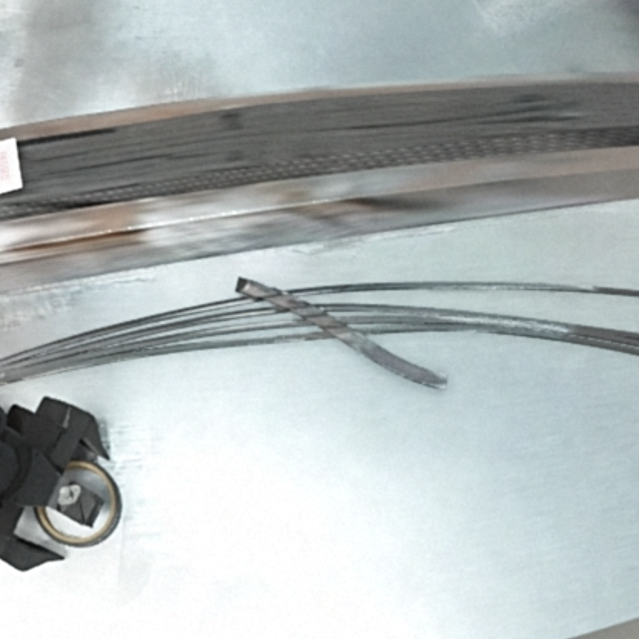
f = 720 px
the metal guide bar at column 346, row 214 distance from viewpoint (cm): 73.7
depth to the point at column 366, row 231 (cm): 78.0
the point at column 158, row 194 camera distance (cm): 68.3
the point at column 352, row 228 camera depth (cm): 76.7
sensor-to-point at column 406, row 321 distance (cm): 75.8
